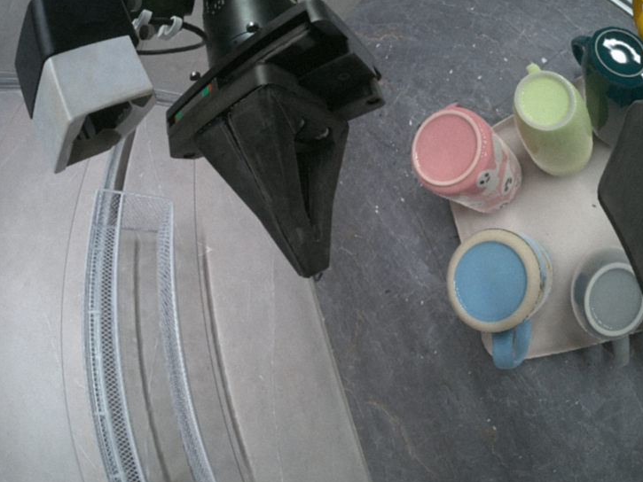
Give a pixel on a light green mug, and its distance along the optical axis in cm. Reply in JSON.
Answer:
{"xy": [564, 112], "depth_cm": 14.7}

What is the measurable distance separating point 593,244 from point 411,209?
25.4cm

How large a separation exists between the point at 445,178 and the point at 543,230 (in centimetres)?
14.1

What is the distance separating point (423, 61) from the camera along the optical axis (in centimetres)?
37.6

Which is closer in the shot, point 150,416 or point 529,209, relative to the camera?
point 529,209

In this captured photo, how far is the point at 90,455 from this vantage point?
8.75 inches

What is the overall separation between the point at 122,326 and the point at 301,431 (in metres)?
0.35

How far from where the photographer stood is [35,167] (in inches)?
13.80

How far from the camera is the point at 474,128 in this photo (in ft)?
0.66

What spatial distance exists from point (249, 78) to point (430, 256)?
337 millimetres

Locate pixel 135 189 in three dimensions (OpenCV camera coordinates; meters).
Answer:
(-0.381, -0.105, 0.489)

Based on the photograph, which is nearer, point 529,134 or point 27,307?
point 529,134

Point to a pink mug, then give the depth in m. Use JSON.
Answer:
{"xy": [474, 151], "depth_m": 0.204}

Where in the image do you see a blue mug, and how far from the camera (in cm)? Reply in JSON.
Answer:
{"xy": [483, 289], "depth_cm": 19.8}

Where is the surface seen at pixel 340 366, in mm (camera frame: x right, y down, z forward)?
(34, 236, 497)

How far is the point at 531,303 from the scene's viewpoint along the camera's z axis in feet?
0.54

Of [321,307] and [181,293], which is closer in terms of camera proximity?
[181,293]

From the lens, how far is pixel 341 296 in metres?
0.51

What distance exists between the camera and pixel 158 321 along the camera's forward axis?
40.4 cm

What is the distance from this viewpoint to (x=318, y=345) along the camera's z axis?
0.55 m
